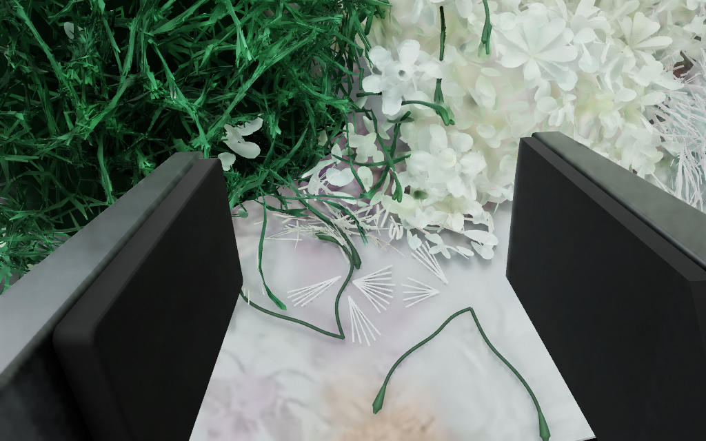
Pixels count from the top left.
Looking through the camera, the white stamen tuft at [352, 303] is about 23.5 centimetres away.
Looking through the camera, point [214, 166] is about 6.8 centimetres away.
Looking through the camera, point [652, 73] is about 24.8 centimetres away.
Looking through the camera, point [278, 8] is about 19.7 centimetres away.
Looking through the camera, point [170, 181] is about 6.0 centimetres away.
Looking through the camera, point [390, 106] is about 22.8 centimetres away.
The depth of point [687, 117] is 26.5 centimetres.
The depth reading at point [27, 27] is 17.0 centimetres.
